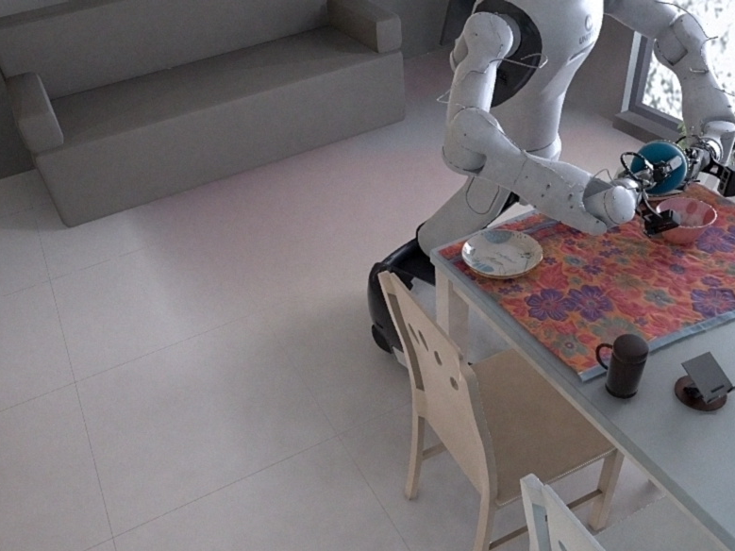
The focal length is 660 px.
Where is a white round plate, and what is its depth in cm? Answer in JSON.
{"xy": [490, 248], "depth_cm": 174.8}
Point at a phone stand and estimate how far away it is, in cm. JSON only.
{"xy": [709, 393], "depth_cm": 126.9}
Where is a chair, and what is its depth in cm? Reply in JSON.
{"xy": [495, 443], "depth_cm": 167.1}
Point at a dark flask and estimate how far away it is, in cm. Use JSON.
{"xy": [616, 380], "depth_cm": 132.0}
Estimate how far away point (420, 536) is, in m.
2.005
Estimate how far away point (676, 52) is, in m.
1.748
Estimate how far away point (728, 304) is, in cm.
151.1
